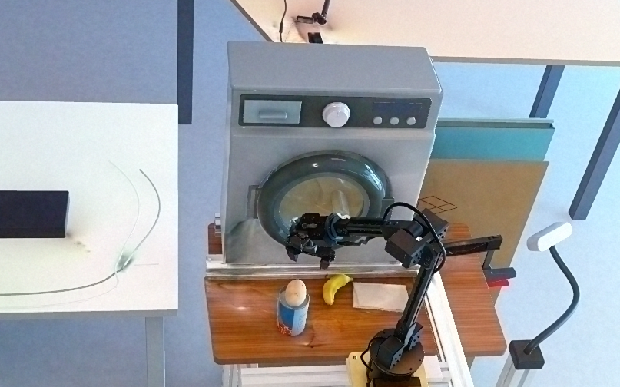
depth check: the washing machine soap drawer near (264, 112) vs the yellow banana near (330, 287), which is farther -> the yellow banana
Looking at this photo, what's the depth of the spot at (283, 352)? -> 1.76 metres
Farther one, the grey washing machine near (389, 82) or the beige cloth near (388, 293)? -> the beige cloth
